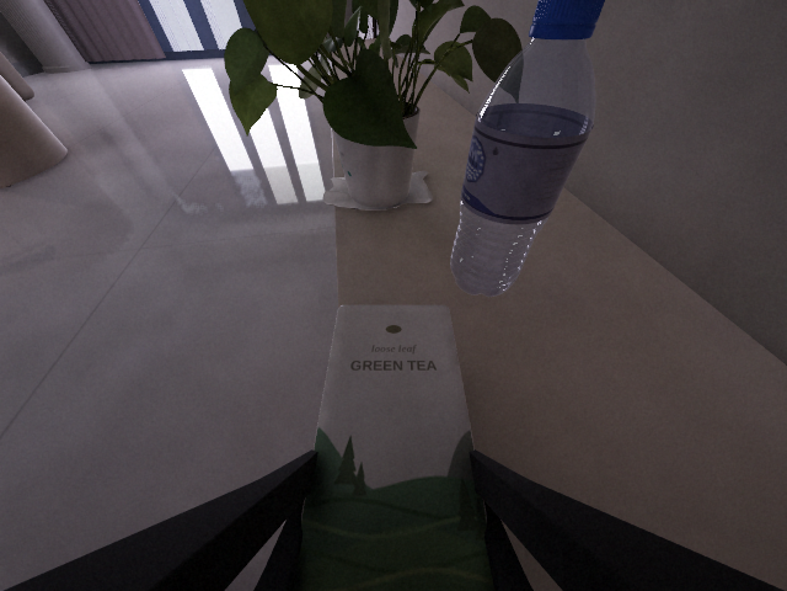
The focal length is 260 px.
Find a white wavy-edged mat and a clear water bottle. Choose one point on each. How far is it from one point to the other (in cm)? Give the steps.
White wavy-edged mat: at (418, 184), depth ≈ 39.2 cm
Clear water bottle: at (525, 100), depth ≈ 13.6 cm
Offset in the image plane ≈ 7.3 cm
Depth offset = 39.2 - 13.6 = 25.6 cm
Distance = √(offset in the image plane² + depth offset²) = √(7.3² + 25.6²) = 26.6 cm
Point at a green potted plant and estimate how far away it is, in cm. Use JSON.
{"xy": [371, 94], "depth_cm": 18.1}
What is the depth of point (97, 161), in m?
1.199
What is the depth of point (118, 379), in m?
0.504
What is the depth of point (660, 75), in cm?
25.6
